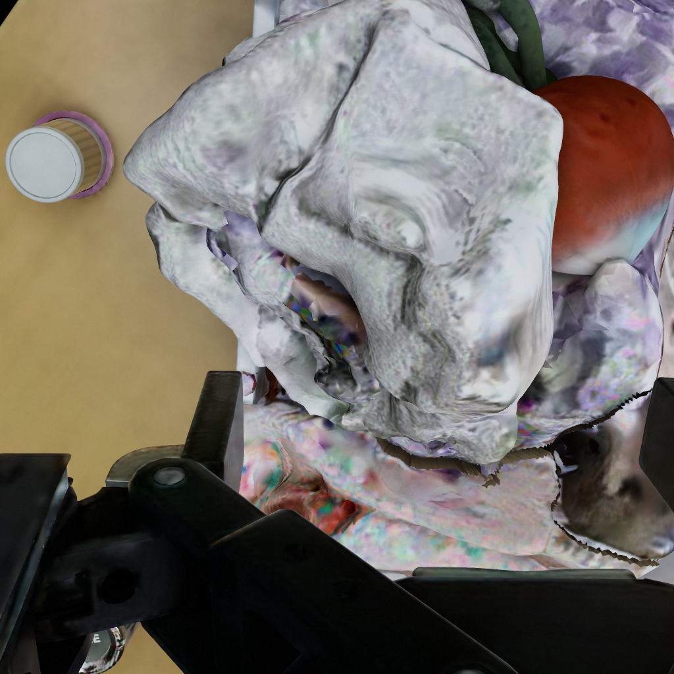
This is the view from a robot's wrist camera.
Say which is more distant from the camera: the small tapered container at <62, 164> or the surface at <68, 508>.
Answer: small tapered container at <62, 164>
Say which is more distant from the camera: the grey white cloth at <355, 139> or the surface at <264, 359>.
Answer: surface at <264, 359>
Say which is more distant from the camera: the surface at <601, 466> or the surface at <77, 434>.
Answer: surface at <77, 434>
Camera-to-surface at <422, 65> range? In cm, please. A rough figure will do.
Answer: 26
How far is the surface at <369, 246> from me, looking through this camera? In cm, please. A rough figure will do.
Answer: 26
